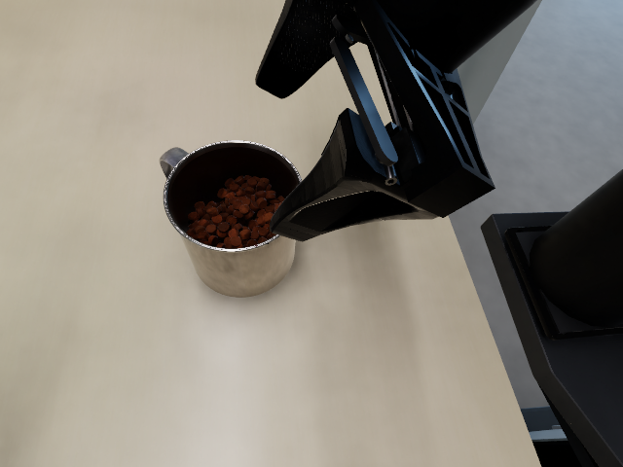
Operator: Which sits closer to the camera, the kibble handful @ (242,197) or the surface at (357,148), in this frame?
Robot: the surface at (357,148)
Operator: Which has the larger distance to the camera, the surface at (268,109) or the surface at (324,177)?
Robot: the surface at (268,109)
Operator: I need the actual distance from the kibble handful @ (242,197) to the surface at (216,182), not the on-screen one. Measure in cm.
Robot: around 2.5 cm
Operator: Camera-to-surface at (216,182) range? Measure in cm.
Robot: around 26.8 cm
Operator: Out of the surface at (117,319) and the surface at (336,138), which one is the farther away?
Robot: the surface at (117,319)
